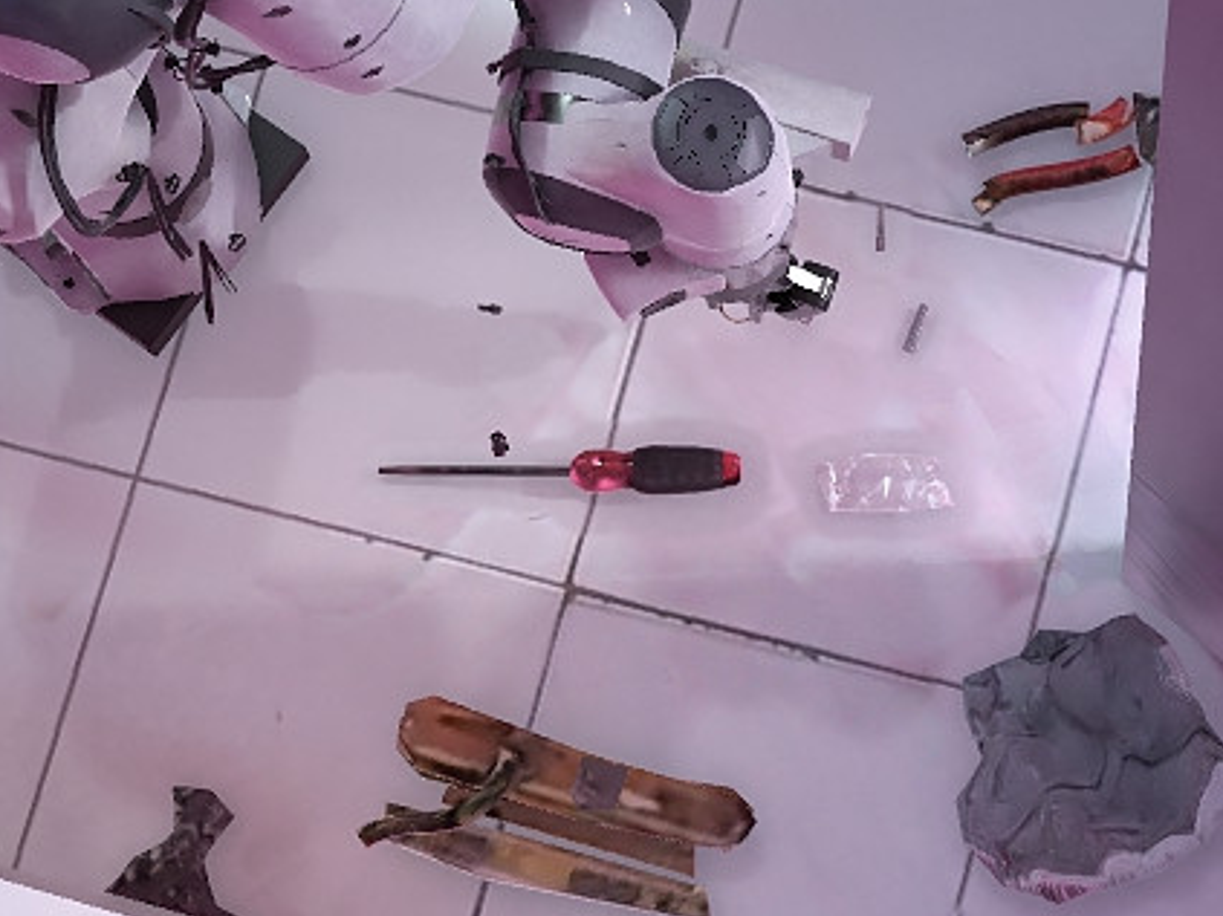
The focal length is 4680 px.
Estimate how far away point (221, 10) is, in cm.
247.0
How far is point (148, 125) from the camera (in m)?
2.872
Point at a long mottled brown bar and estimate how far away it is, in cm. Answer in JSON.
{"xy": [510, 856], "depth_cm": 298.7}
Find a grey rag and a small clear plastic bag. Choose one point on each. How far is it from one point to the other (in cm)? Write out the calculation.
Grey rag: at (1123, 729), depth ≈ 295.5 cm
Small clear plastic bag: at (891, 478), depth ≈ 303.7 cm
Gap across the image ≈ 21.1 cm
Depth gap = 303.7 − 295.5 = 8.2 cm
Distance = √(gap across the image² + depth gap²) = √(21.1² + 8.2²) = 22.6 cm
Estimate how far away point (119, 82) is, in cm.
276.6
